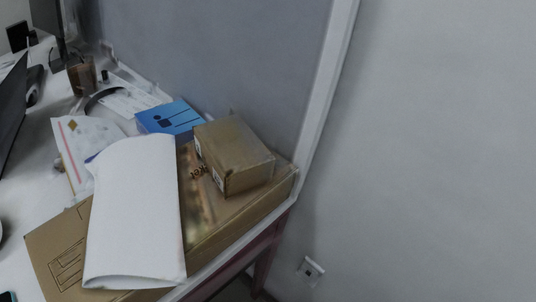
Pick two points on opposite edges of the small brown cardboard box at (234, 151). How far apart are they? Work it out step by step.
Physical span ≈ 9.7 cm
Edge pixels: (206, 167), (258, 138)
Span in pixels = √((258 - 206)² + (167 - 138)²) = 60 px
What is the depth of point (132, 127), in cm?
63.1
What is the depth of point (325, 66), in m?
0.330
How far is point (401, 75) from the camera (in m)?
0.300
